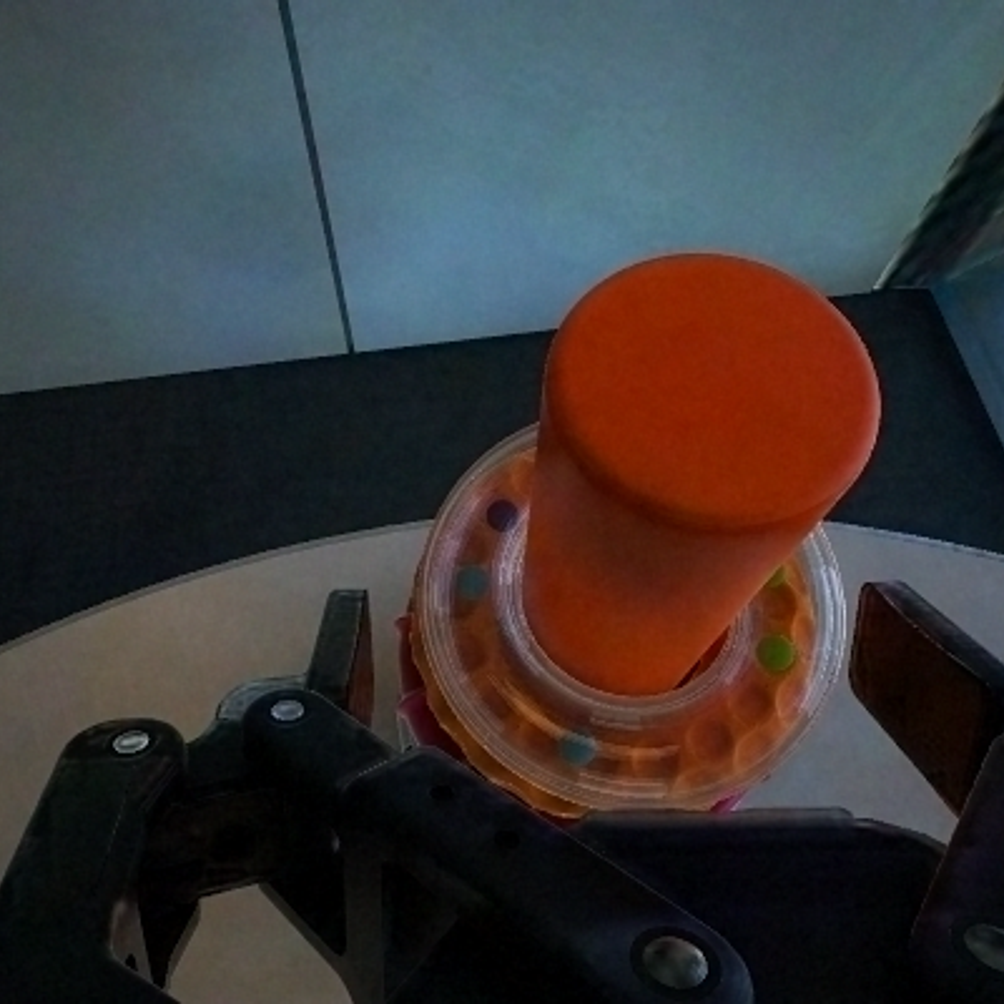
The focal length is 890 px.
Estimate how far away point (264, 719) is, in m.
0.11
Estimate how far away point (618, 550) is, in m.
0.11
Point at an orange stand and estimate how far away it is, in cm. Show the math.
Position in the image: (681, 350)
Opposite edges: (547, 356), (782, 562)
Span in the image = √((782 - 547)² + (562 - 356)²) = 313 px
True span ≈ 3.9 cm
Depth = focal length × true span / span in the image = 890 × 3.9 / 313 = 11.1 cm
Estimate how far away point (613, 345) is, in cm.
11.0
